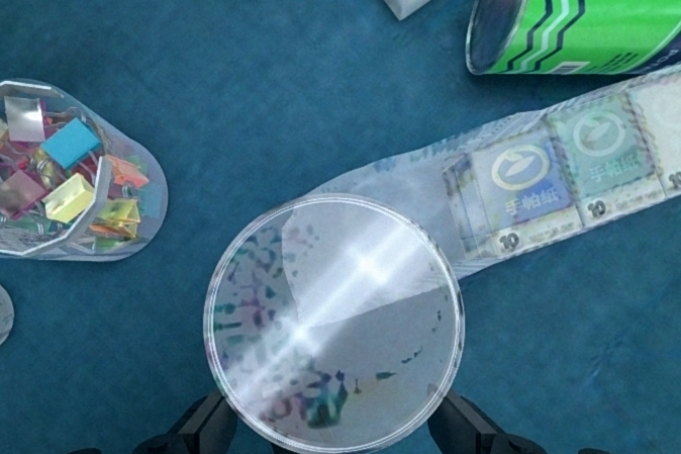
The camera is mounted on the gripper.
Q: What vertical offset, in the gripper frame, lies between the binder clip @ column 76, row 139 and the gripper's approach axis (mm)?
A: 132 mm up
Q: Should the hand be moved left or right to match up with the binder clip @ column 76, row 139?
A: Left
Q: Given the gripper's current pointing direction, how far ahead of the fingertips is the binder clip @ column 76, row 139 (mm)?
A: 28 mm
